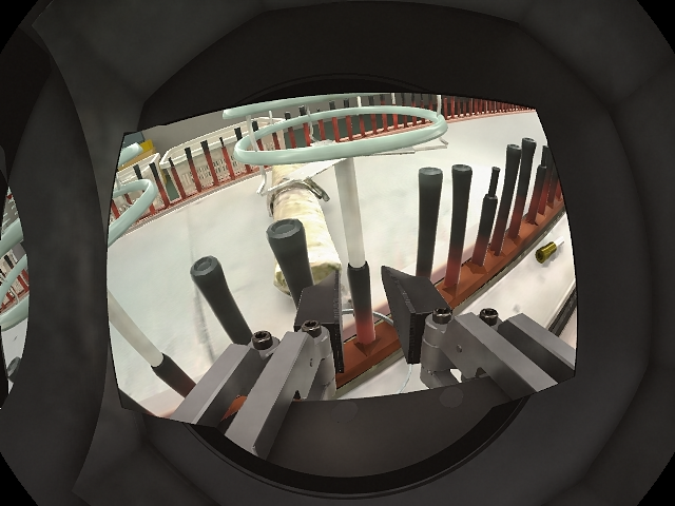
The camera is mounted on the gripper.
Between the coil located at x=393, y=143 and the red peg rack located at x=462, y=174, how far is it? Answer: 5.4in.
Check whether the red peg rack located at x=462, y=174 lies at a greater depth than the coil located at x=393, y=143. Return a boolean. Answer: True
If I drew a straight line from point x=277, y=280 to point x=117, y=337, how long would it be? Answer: 11.0in.
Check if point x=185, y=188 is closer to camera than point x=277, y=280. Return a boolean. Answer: False
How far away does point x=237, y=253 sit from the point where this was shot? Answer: 16.6in.
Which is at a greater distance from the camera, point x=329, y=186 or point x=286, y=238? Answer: Point x=329, y=186.
